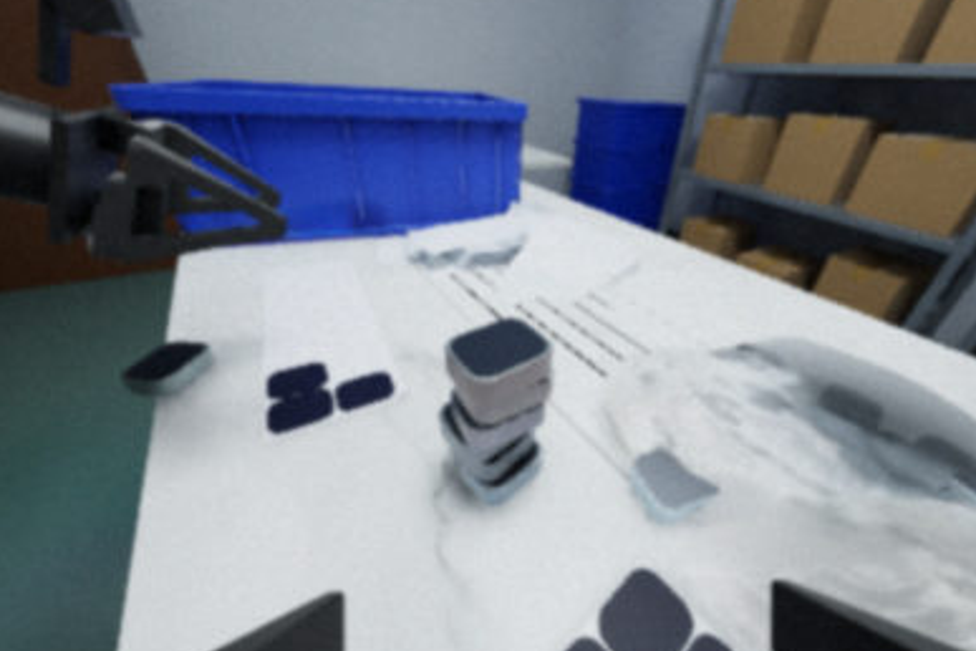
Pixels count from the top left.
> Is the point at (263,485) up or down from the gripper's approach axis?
down
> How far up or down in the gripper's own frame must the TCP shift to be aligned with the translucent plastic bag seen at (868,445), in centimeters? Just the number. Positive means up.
-4.9
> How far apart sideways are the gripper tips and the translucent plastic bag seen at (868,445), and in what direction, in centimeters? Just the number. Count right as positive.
26.3
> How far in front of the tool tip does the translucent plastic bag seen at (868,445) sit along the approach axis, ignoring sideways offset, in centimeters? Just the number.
22.6
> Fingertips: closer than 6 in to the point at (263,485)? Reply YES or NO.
NO
